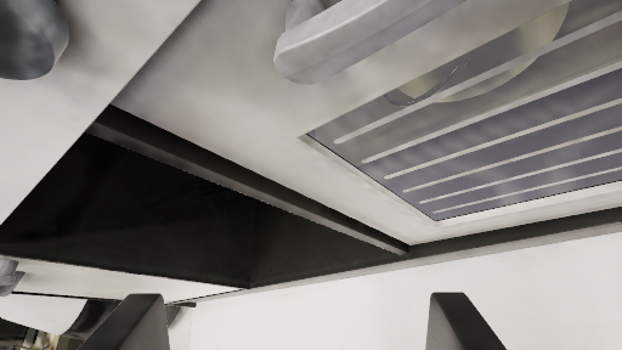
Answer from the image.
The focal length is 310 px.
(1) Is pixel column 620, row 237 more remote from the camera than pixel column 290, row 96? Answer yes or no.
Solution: yes
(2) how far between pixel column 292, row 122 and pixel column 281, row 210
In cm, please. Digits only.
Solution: 41.0
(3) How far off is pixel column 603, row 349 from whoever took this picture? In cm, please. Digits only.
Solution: 30.1
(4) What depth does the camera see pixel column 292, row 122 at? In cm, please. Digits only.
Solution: 16.2
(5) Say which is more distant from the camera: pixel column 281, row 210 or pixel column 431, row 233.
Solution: pixel column 281, row 210
